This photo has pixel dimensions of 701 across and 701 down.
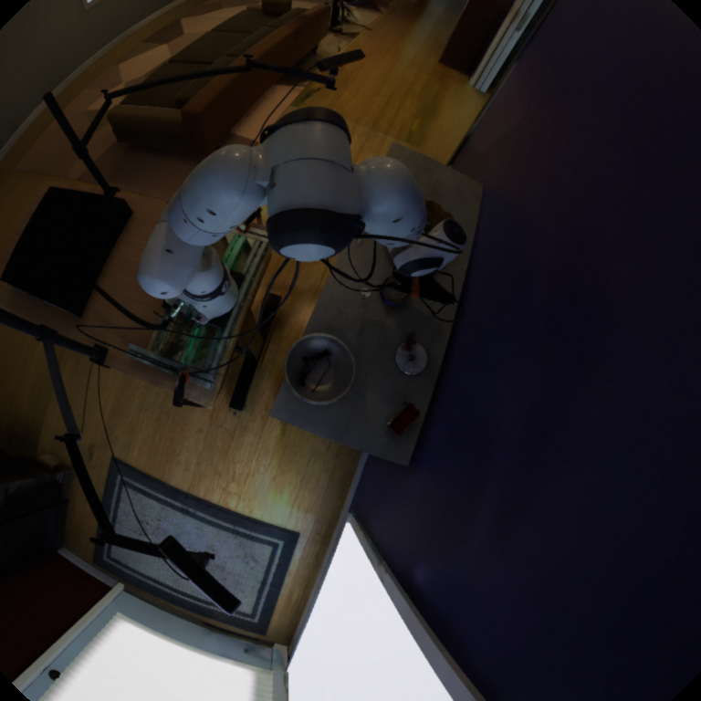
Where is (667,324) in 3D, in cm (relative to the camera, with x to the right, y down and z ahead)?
(41.3, -3.4, 28.3)

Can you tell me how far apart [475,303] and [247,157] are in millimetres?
831

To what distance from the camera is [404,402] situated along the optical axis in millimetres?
968

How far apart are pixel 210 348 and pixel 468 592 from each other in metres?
0.861

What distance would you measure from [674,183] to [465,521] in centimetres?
73.7

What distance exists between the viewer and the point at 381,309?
1034 millimetres

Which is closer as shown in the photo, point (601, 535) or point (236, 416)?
point (601, 535)

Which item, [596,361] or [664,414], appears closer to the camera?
[664,414]

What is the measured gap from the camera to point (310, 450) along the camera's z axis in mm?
1634

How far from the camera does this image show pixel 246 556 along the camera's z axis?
1.452m

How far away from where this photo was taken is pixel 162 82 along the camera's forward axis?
73.0cm

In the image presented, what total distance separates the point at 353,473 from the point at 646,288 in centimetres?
156.4

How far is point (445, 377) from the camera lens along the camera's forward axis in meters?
1.012

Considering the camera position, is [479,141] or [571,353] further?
[479,141]

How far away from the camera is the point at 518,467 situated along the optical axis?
509mm

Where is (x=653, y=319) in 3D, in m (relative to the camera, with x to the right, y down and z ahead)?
(0.414, -0.042, 0.311)

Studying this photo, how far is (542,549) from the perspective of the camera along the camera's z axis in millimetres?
364
